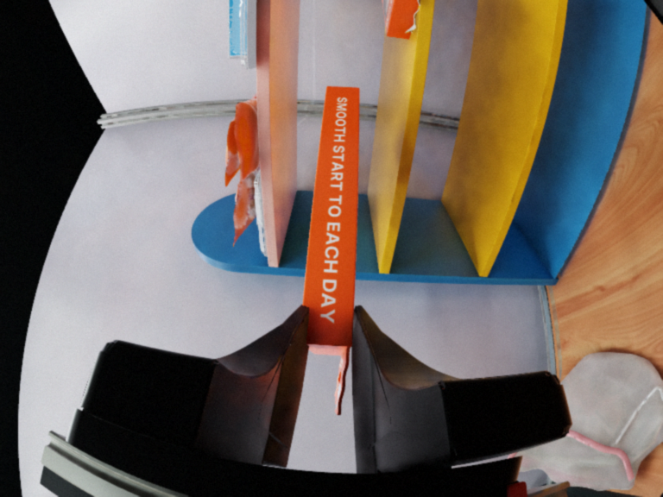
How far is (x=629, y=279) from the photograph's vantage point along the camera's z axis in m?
0.225

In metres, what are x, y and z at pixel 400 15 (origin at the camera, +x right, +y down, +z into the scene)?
(0.057, -0.194, 0.196)

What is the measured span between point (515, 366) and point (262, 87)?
512mm

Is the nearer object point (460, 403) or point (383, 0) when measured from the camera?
point (460, 403)

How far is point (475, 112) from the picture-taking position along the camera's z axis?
14.37 inches

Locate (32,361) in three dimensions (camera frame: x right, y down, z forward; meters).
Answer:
(-0.568, 0.214, 0.346)

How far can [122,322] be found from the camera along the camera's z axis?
1.318 feet

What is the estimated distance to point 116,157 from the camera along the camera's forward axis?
1.796 ft

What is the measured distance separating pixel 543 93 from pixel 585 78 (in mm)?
164

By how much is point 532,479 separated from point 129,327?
70.0 centimetres

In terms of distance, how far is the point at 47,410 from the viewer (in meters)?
0.314

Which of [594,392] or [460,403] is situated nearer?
[460,403]

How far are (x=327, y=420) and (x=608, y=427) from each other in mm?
346

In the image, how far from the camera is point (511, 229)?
45.7 centimetres

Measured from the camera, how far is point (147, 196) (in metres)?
0.504

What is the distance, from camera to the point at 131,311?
1.347 feet

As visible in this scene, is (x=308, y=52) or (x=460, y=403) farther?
(x=308, y=52)

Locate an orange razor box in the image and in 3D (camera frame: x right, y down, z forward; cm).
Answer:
[325,262], at (-0.3, 0.7, 14.4)
